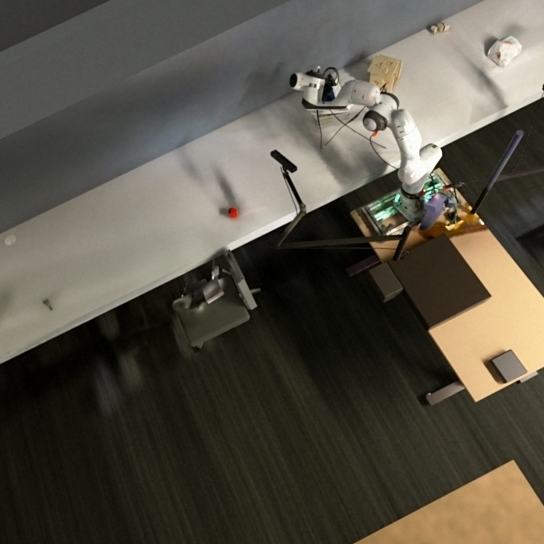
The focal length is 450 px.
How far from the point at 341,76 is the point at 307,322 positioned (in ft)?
5.654

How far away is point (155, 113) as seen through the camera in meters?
2.516

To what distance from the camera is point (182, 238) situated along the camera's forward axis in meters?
2.594

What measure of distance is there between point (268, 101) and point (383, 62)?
72.1 cm

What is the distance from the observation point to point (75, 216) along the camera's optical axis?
8.943 feet

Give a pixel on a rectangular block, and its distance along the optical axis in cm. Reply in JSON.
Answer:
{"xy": [379, 276], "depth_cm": 240.9}

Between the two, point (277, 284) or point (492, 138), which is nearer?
point (277, 284)

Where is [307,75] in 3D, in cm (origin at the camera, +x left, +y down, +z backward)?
(-17.9, -100.9, -233.8)

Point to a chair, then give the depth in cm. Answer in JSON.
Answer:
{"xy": [195, 311], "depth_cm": 279.7}

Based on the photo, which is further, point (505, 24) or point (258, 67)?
point (505, 24)

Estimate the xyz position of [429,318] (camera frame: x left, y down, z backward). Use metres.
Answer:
(-0.801, 0.237, -2.308)

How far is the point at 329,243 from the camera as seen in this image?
221.6 centimetres

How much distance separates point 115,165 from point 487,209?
280.0 centimetres

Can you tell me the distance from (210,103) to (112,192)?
807 millimetres

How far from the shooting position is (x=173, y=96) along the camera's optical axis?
8.111ft

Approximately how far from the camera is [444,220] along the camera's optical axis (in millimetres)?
2597

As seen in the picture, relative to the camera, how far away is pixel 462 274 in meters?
2.375

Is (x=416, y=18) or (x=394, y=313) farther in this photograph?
(x=394, y=313)

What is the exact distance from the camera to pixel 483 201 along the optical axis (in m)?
3.631
